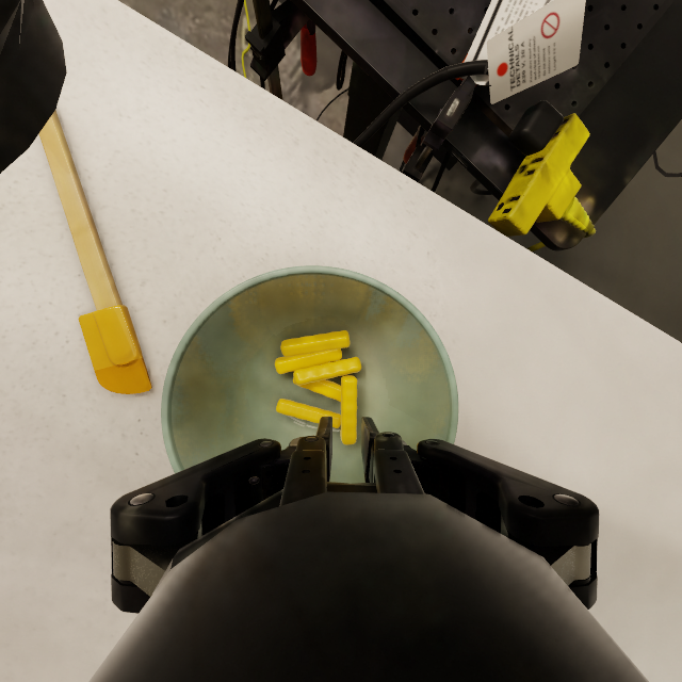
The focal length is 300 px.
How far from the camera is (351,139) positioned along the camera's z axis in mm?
591

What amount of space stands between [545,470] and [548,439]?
0.097 feet

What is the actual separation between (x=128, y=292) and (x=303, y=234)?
147 mm

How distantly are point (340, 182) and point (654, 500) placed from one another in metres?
0.418

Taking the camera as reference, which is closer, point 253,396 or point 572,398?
point 253,396

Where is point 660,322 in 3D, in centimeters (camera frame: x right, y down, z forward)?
(131.4, -7.7, 123.2)

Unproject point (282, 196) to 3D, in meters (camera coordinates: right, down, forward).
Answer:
(-0.047, -0.116, 0.241)

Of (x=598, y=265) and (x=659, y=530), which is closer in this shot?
(x=659, y=530)

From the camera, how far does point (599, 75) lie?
0.309 meters

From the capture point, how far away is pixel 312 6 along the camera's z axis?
0.292 meters

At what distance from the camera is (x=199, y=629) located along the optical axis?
2.6 cm

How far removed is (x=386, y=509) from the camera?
3.8 cm

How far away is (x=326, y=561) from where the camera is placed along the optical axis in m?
0.029

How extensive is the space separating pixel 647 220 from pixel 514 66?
57.14 inches

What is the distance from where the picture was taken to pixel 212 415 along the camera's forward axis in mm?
200

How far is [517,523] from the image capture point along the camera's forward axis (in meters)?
0.077
